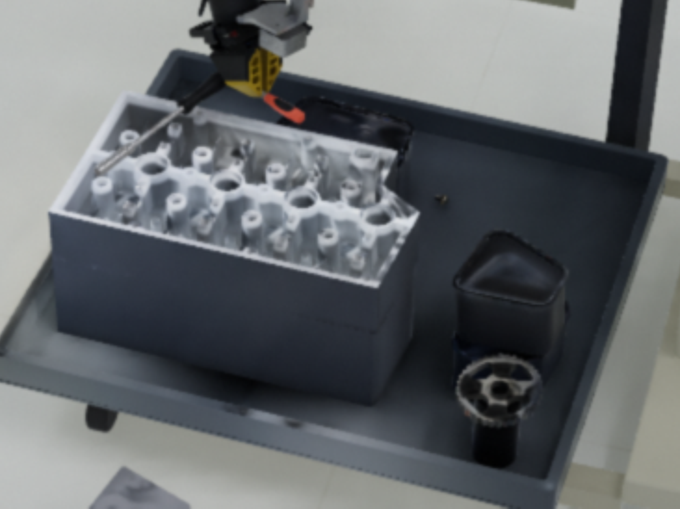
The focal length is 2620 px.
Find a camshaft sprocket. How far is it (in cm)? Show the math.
Position in the image: (517, 394)
Endpoints: (455, 390), (542, 390)
Size in pixels = 542 − 455 = 87 px
Real size ≈ 9.5 cm
Depth = focal length × real size ÷ size in pixels = 2620 × 9.5 ÷ 87 = 286.1 cm
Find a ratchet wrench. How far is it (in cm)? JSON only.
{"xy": [214, 80], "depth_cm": 301.3}
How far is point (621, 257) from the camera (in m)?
3.168
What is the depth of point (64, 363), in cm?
293.5
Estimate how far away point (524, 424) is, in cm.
294.7
